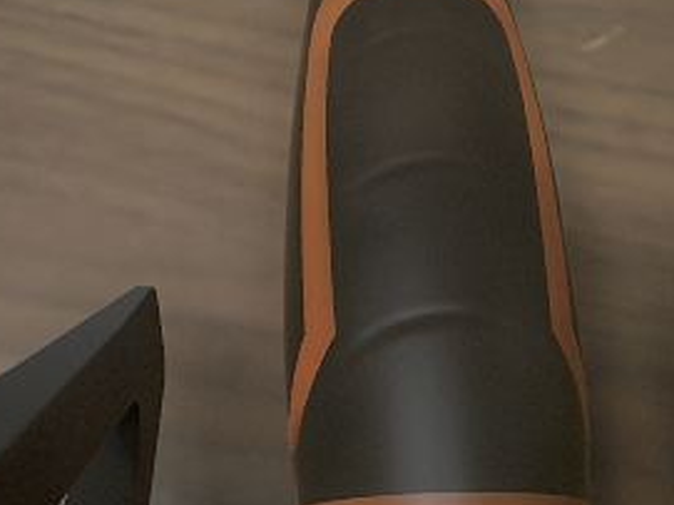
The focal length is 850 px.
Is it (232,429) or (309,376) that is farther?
(232,429)

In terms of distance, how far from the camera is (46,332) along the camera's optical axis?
0.129 meters

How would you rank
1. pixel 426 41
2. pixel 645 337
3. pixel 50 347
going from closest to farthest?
pixel 50 347, pixel 426 41, pixel 645 337

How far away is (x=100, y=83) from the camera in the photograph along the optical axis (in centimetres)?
14.4

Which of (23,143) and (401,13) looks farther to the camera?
(23,143)

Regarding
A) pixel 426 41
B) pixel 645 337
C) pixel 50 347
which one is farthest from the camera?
pixel 645 337

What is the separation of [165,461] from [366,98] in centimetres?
5.9

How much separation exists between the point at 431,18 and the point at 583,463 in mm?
56

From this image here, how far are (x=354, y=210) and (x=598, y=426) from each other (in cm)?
5.4

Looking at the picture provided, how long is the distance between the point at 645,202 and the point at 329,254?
64 mm

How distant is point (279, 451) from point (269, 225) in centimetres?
3.5

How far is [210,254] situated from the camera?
13.4 cm

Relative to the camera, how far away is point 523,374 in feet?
0.298

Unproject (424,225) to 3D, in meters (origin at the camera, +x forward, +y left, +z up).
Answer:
(0.095, -0.010, 0.003)

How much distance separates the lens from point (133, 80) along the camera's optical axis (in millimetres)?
144

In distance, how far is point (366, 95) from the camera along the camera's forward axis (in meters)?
0.103

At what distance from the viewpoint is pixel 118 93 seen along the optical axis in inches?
5.64

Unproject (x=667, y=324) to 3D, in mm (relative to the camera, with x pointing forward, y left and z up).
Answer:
(130, -50, -11)

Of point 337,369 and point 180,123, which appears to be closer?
point 337,369

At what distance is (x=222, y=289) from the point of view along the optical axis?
0.132m

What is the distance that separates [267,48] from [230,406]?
6.2 centimetres

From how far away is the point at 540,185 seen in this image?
10.3 centimetres

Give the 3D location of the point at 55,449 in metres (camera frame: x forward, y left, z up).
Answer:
(0.070, 0.023, -0.016)
